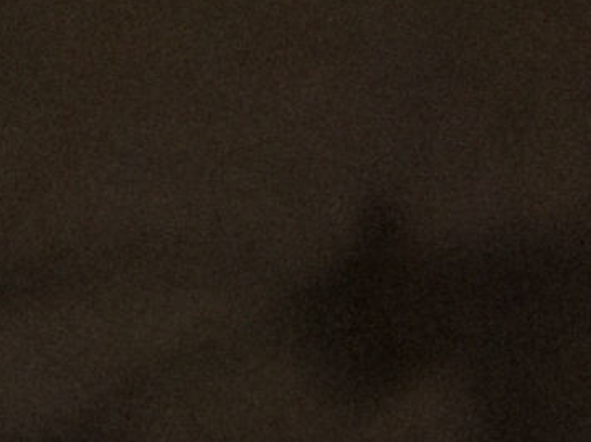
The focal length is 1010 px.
1. In this picture, how far from the camera is the point at (241, 421), in m? Tell me briefly.
Estimated at 0.427 metres.
2. Between the point at (202, 177) and the point at (357, 192), which is at greater depth? Answer in a sentence.
The point at (357, 192) is farther.
3. How far away from the viewer does the point at (35, 244) sit, in m? Answer in a sentence.
The depth is 0.345 metres.
4. Along the viewing direction, how far away is the point at (416, 154), in m? Answer in a sentence.
Its depth is about 0.501 metres.
5. What's the camera depth reading for the point at (288, 276), in m? Tell me briefly.
Maybe 0.440 metres.
6. Checking: how far is the point at (401, 299) from my camera right now, in m? Tell me briefly.
0.502 metres from the camera.
